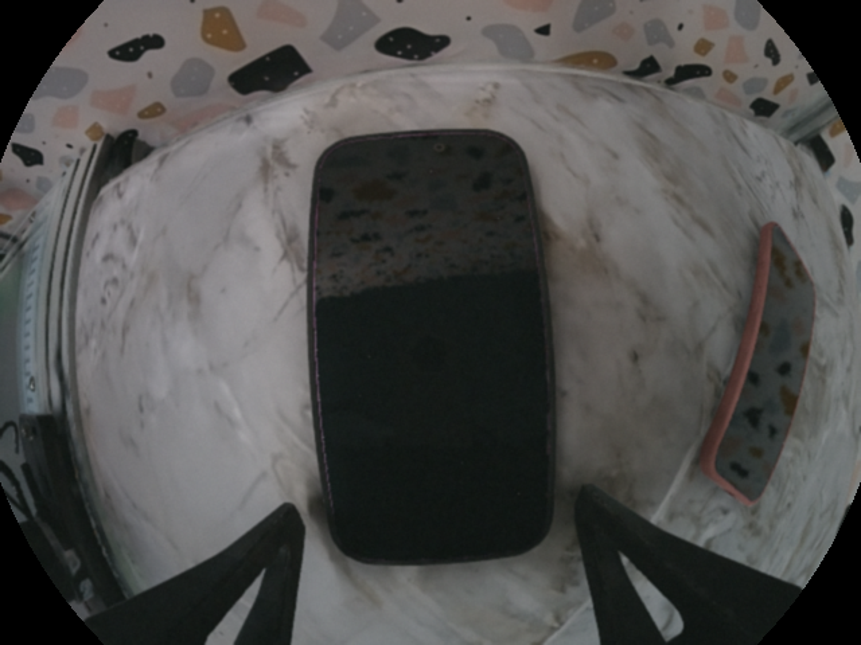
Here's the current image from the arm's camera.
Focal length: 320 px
Suppose you drive the end effector forward by 4 centimeters. Would you still come up short of the phone @ <786, 340>?

no

In image space from the wrist cam, does the gripper go up or down toward the phone @ <786, 340>? Tell me briefly.

It's up.

Whether the phone @ <786, 340> is to the gripper's right.

yes

